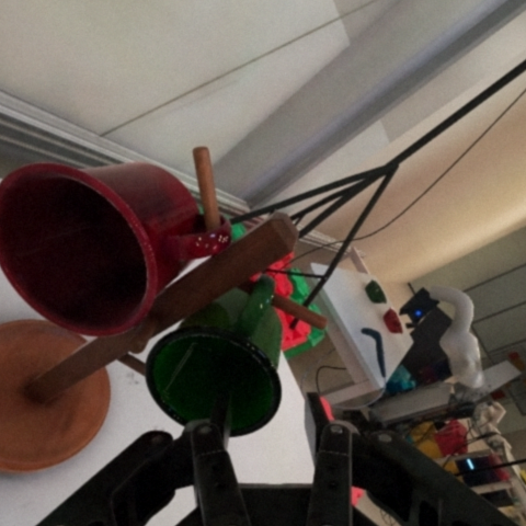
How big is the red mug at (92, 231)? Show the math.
Physical size ~ 12.0 cm
Edges: (19, 295), (165, 169)
Apparent size = sqrt((165 - 19)**2 + (295 - 169)**2) = 193 px
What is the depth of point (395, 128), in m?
1.19
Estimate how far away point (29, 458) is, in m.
0.29
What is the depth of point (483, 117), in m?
1.42
